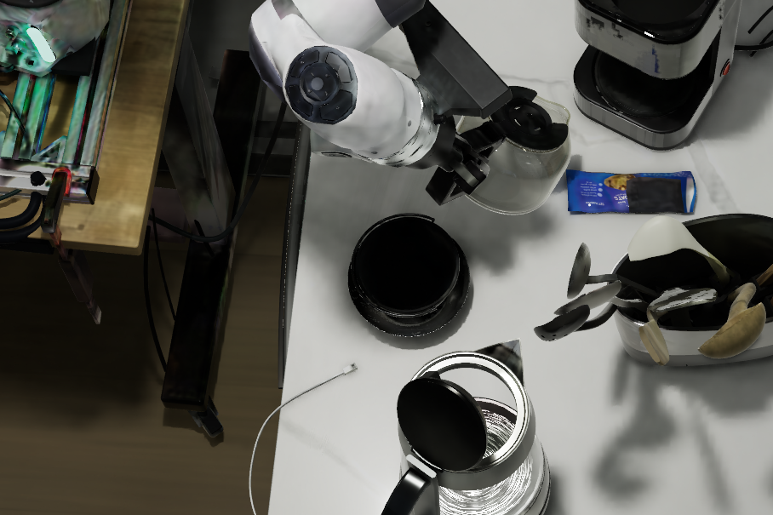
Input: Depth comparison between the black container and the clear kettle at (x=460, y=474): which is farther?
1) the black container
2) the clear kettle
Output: 1)
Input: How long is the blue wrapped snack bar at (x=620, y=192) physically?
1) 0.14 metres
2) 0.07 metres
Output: 1)
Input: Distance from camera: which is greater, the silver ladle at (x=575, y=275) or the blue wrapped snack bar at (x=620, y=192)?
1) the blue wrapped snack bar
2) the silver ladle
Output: 1)
